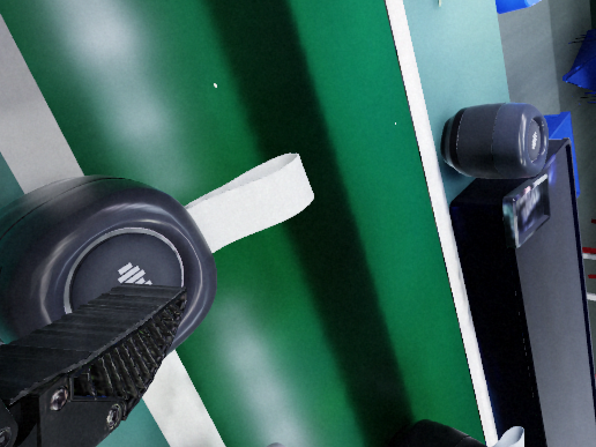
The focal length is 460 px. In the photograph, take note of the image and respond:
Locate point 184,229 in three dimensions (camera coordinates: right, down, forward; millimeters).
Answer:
(-66, 3, 284)

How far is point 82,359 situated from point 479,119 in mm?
648

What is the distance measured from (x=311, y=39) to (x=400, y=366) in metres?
0.489

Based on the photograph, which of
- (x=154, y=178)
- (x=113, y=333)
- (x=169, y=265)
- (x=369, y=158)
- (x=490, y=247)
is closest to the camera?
(x=113, y=333)

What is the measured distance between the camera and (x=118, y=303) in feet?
0.538

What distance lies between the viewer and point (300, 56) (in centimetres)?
51.4

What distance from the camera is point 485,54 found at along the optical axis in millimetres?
793

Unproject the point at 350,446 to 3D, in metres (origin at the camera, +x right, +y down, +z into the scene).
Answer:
(0.074, 0.300, 0.640)

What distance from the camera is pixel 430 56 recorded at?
2.220 ft

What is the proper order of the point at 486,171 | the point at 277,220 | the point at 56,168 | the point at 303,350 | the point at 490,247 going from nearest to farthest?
1. the point at 277,220
2. the point at 56,168
3. the point at 303,350
4. the point at 486,171
5. the point at 490,247

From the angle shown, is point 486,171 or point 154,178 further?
point 486,171

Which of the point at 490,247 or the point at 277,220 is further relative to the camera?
the point at 490,247

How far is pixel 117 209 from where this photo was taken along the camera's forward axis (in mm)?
259

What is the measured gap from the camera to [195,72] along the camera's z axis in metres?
0.435

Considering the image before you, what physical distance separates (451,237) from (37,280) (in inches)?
25.69

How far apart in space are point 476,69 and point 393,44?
0.244m

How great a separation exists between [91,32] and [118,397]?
0.328 metres

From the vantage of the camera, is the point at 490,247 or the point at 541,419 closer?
the point at 490,247

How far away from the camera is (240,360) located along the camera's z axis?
1.656ft

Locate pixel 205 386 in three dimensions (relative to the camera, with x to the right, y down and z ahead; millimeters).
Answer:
(-89, 159, 480)

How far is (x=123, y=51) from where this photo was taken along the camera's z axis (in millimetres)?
392

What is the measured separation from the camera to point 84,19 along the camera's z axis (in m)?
0.371

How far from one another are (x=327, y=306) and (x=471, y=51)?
51.9cm
